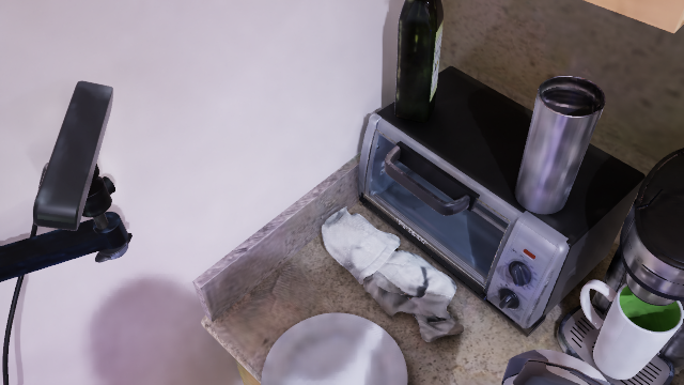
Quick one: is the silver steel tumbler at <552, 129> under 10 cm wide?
Yes.
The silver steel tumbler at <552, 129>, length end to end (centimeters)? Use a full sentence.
Judging from the image, the silver steel tumbler at <552, 129> is about 19.5 cm long.
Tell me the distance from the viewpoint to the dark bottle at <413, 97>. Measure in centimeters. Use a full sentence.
In this image, the depth of the dark bottle at <413, 97> is roughly 96.6 cm.
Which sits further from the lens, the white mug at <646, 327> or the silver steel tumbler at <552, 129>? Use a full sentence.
Between the silver steel tumbler at <552, 129> and the white mug at <646, 327>, the one lying at greater depth is the white mug.
